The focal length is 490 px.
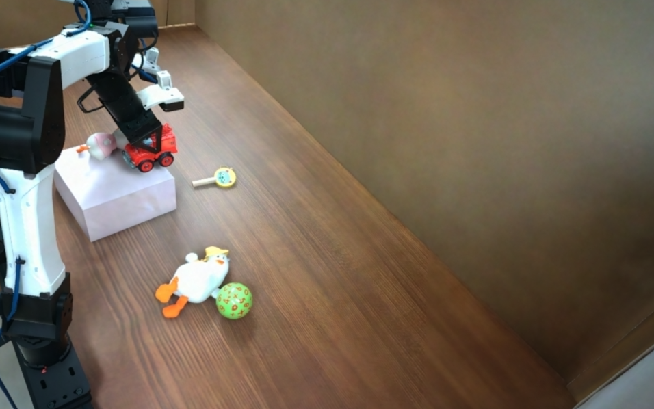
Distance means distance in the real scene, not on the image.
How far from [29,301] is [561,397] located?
36.04 inches

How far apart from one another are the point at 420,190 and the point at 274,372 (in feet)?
1.653

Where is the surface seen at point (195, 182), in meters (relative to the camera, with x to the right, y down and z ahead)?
(-0.307, -0.052, 1.135)

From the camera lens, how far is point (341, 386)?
857 millimetres

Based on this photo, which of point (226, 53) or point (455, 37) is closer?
point (455, 37)

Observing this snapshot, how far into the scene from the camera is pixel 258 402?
81.1 cm

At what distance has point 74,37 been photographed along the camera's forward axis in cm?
67.6

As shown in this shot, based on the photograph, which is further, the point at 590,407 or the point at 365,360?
the point at 365,360

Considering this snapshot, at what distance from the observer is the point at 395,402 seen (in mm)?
853

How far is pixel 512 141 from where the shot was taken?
34.23 inches

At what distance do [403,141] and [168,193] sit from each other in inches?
20.59

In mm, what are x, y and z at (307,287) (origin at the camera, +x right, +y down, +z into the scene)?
(-40, 169, 995)

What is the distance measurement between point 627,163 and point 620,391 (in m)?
0.327

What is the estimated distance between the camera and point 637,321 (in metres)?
0.792

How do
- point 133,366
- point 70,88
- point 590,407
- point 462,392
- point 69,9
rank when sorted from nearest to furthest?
point 590,407 < point 133,366 < point 462,392 < point 70,88 < point 69,9

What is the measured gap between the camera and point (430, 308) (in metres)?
1.012

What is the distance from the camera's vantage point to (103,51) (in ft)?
2.374
